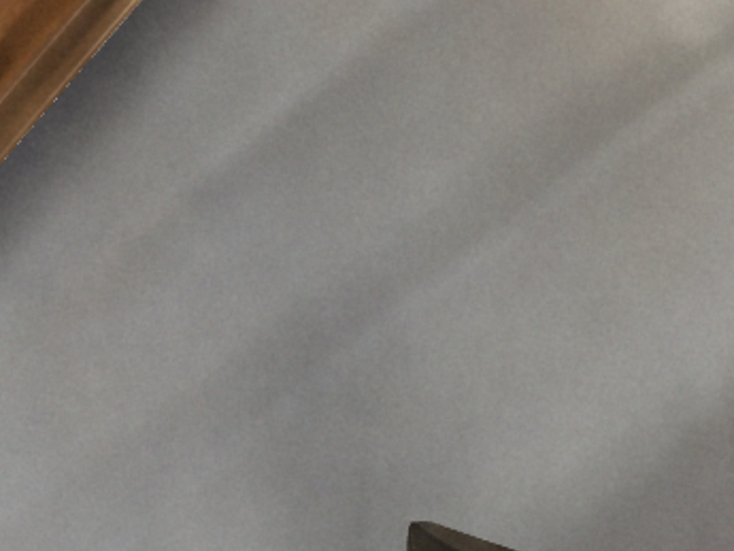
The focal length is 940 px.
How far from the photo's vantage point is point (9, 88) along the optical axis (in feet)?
0.54

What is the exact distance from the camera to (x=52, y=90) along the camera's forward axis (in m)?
0.17

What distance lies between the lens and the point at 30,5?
0.573 ft

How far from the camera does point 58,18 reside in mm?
169
